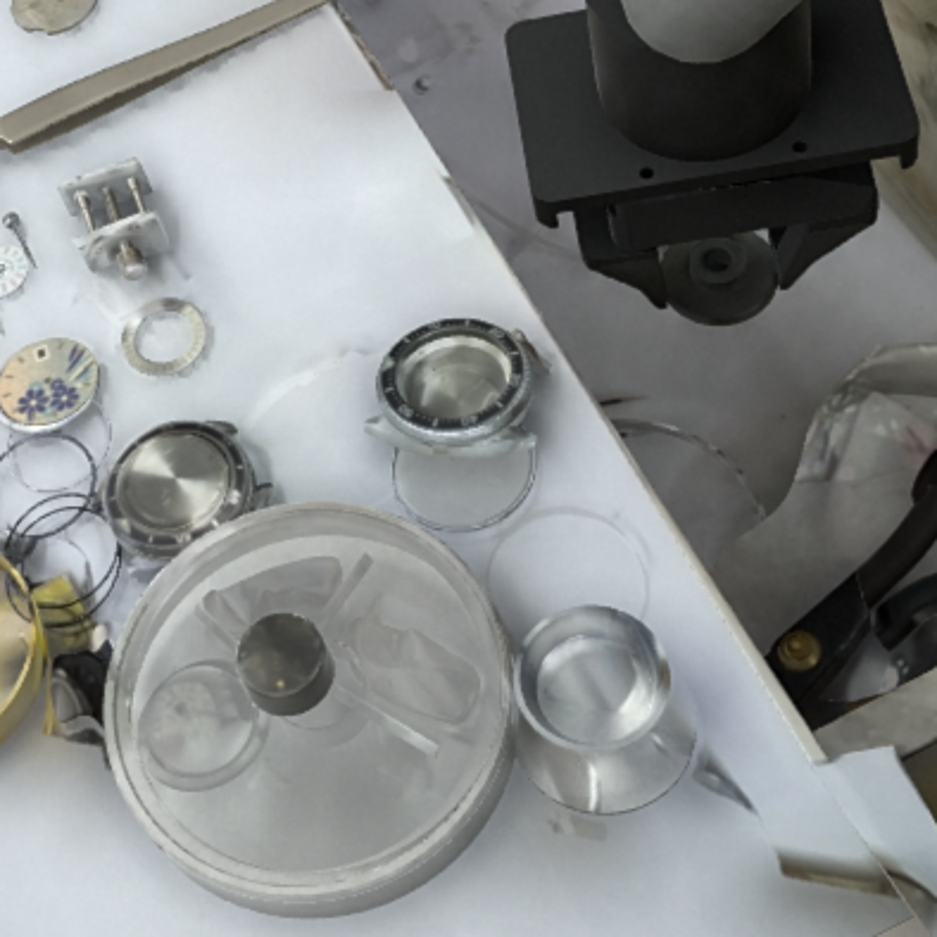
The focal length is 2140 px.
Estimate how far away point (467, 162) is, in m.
0.802
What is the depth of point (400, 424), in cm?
52.5
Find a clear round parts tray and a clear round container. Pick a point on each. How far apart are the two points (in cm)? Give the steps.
Clear round parts tray: at (422, 766), depth ≈ 47.3 cm
Clear round container: at (593, 717), depth ≈ 46.5 cm
Gap in the image plane ≈ 3.9 cm
Depth gap = 47.3 - 46.5 = 0.8 cm
Straight-line distance = √(gap in the image plane² + depth gap²) = √(3.9² + 0.8²) = 4.0 cm
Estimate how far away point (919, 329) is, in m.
0.716
